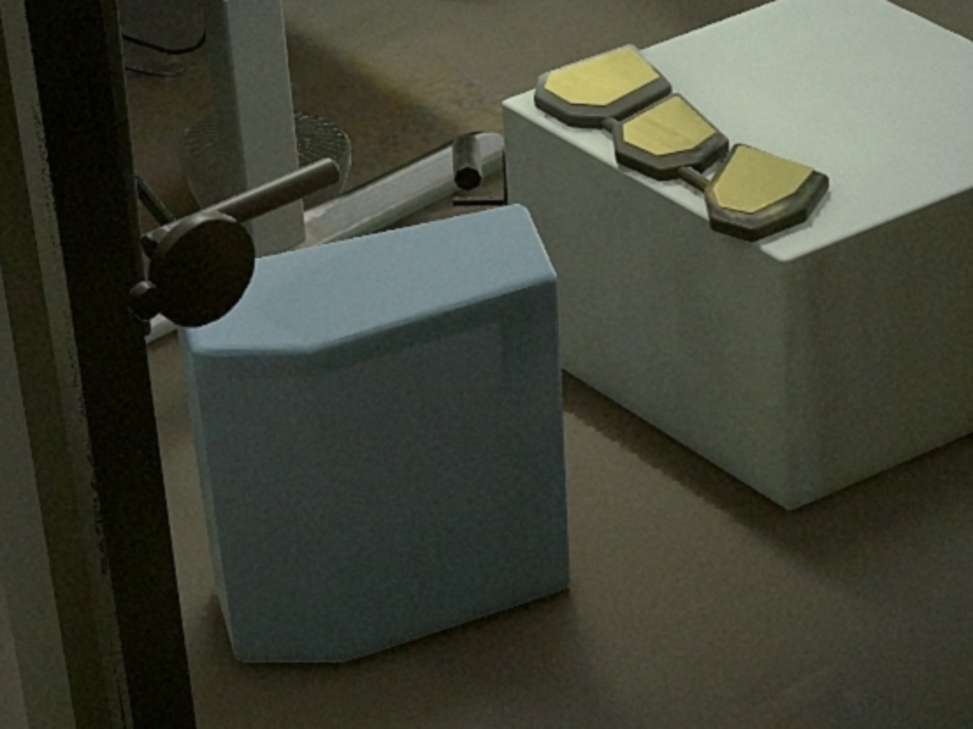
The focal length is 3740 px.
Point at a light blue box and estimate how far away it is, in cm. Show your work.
Pixel: (429, 362)
Opposite edges: (357, 237), (415, 639)
Apparent span = √((415 - 357)² + (639 - 237)²) = 406 px
Actual span ≈ 42.0 cm
Depth = focal length × actual span / apparent span = 3740 × 42.0 / 406 = 386.9 cm
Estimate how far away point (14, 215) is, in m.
2.511
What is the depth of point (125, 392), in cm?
275.0
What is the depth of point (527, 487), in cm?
377.8
